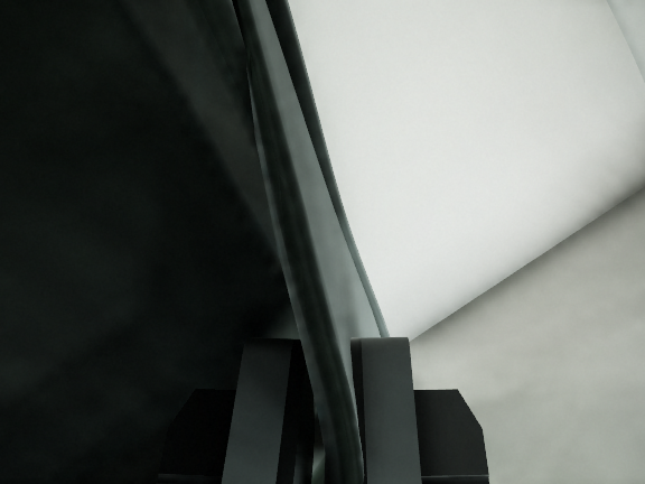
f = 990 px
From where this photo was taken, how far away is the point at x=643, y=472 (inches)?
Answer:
8.1 in
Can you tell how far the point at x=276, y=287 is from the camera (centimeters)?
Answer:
12.6 cm
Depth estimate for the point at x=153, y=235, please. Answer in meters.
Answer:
0.102 m
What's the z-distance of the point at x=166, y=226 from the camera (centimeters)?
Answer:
10.2 cm
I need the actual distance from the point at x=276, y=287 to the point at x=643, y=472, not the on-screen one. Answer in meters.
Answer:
0.117 m
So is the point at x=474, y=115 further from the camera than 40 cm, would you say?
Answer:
No
